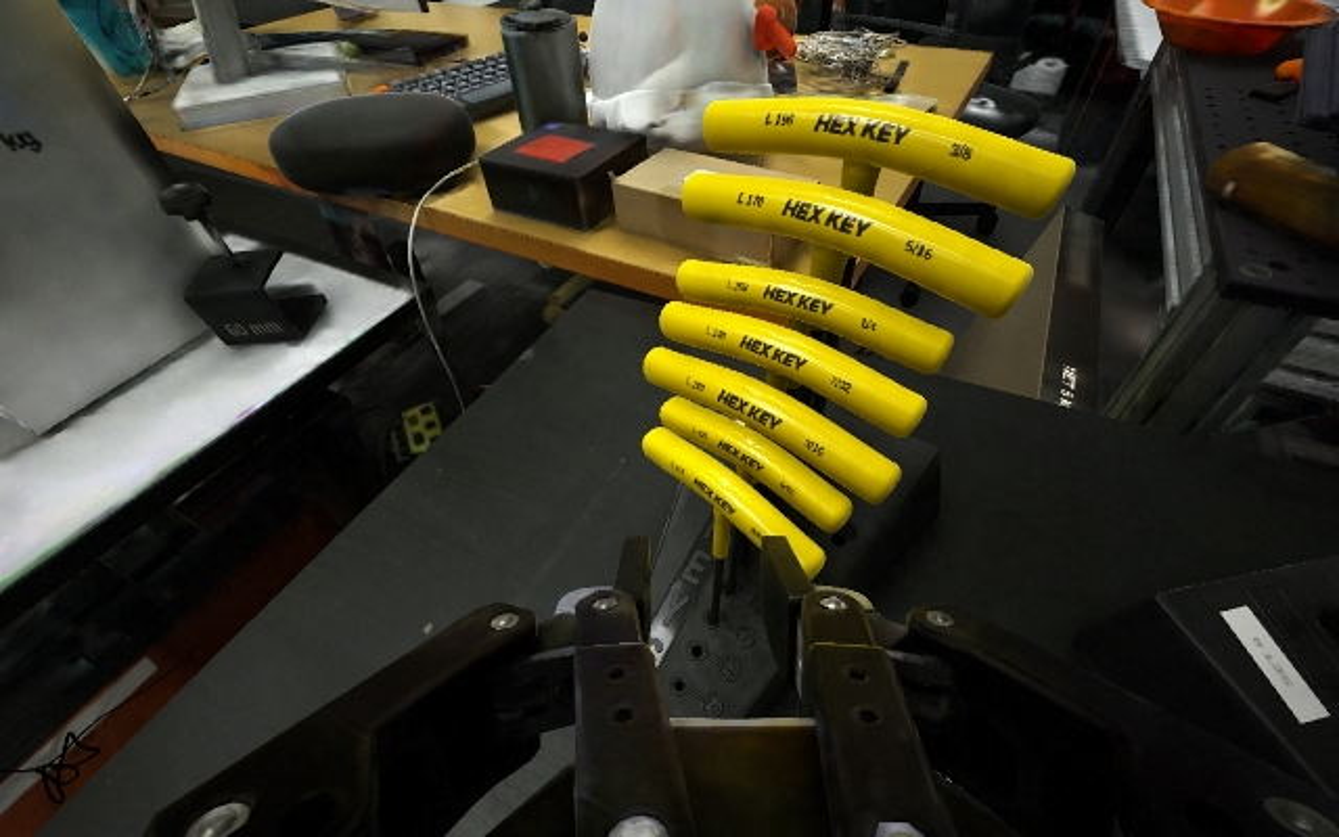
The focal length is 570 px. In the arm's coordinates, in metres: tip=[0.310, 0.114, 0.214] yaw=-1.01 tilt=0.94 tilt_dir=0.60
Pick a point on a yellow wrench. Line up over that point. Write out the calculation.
Yellow wrench: pixel (666, 455)
Where the gripper would land: (703, 711)
Gap right in the image ≈ -0.012 m
Gap up in the image ≈ 0.055 m
Image right, in the arm's axes = (cos(yaw), sin(yaw)) = (cos(-1.01), sin(-1.01)) = (0.532, -0.847)
Image up, in the arm's axes = (-sin(yaw), cos(yaw)) = (0.847, 0.532)
Move = gap right × image right + gap up × image up = -0.012 × (0.532, -0.847) + 0.055 × (0.847, 0.532) = (0.040, 0.039) m
Goal = tip + move = (0.310, 0.114) + (0.040, 0.039) = (0.350, 0.153) m
Distance to move = √(0.040² + 0.039²) = 0.056 m
Lined up already (within 0.02 m)? 0.056 ≥ 0.02, so no
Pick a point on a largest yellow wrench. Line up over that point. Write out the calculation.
Largest yellow wrench: pixel (863, 128)
Where the gripper would land: (703, 711)
Gap right in the image ≈ 0.058 m
Gap up in the image ≈ 0.125 m
Image right, in the arm's axes = (cos(yaw), sin(yaw)) = (cos(-1.01), sin(-1.01)) = (0.532, -0.847)
Image up, in the arm's axes = (-sin(yaw), cos(yaw)) = (0.847, 0.532)
Move = gap right × image right + gap up × image up = 0.058 × (0.532, -0.847) + 0.125 × (0.847, 0.532) = (0.137, 0.017) m
Goal = tip + move = (0.310, 0.114) + (0.137, 0.017) = (0.447, 0.131) m
Distance to move = √(0.137² + 0.017²) = 0.138 m
Lined up already (within 0.02 m)? 0.138 ≥ 0.02, so no
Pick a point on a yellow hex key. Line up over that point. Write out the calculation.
Yellow hex key: pixel (863, 233)
Where the gripper would land: (703, 711)
Gap right in the image ≈ 0.056 m
Gap up in the image ≈ 0.097 m
Image right, in the arm's axes = (cos(yaw), sin(yaw)) = (cos(-1.01), sin(-1.01)) = (0.532, -0.847)
Image up, in the arm's axes = (-sin(yaw), cos(yaw)) = (0.847, 0.532)
Move = gap right × image right + gap up × image up = 0.056 × (0.532, -0.847) + 0.097 × (0.847, 0.532) = (0.112, 0.004) m
Goal = tip + move = (0.310, 0.114) + (0.112, 0.004) = (0.422, 0.118) m
Distance to move = √(0.112² + 0.004²) = 0.112 m
Lined up already (within 0.02 m)? 0.112 ≥ 0.02, so no
